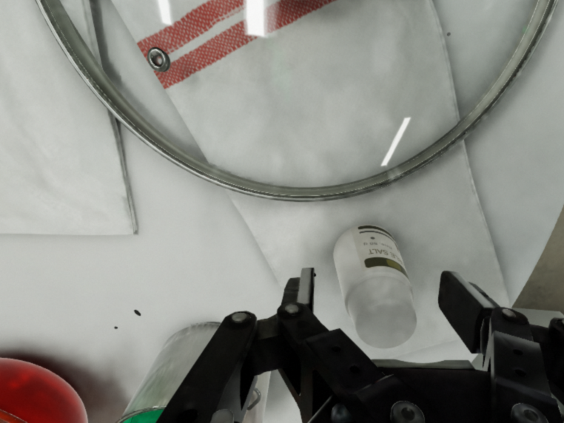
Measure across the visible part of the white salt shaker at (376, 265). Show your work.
Physical span ~ 3.8 cm
Opposite edges: (337, 276), (401, 259)
Apparent span = sqrt((401 - 337)**2 + (276 - 259)**2) = 66 px
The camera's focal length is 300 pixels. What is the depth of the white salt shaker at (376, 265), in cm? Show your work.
Distance from the camera = focal length * physical span / apparent span = 300 * 3.8 / 66 = 17.3 cm
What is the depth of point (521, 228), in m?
0.206
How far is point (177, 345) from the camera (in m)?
0.216
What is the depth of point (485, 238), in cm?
19.9
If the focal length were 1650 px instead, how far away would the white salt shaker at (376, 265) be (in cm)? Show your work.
Distance from the camera = focal length * physical span / apparent span = 1650 * 3.8 / 66 = 95.0 cm
